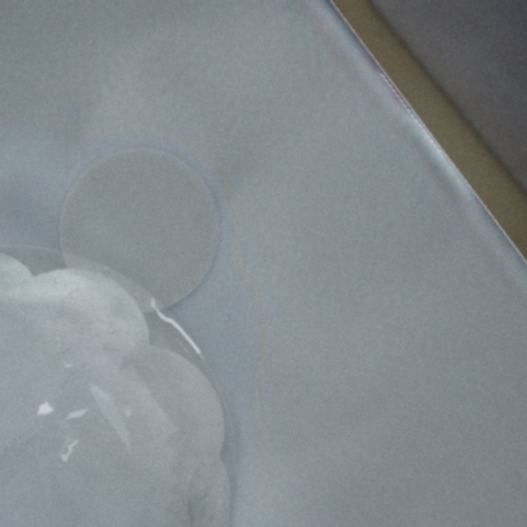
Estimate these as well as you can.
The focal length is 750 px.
How far apart are the jaw tips and the disc seen at (149, 189) in millimetres?
Answer:
161 mm
